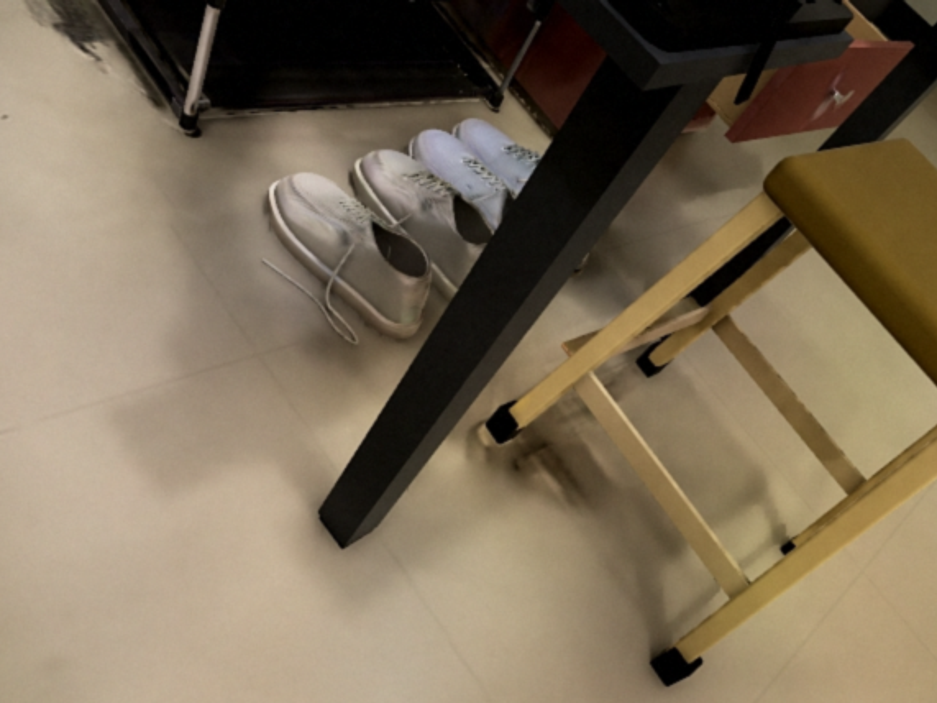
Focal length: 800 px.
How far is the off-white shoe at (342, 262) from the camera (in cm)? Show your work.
Real size ~ 22.3 cm
Endpoints: (267, 207), (421, 320)
Size in the image = sqrt((421 - 267)**2 + (320 - 207)**2) = 191 px
Depth = focal length * real size / size in the image = 800 * 22.3 / 191 = 93.4 cm
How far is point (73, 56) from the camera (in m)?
0.946
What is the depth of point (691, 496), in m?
1.022
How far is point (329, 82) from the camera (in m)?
1.122
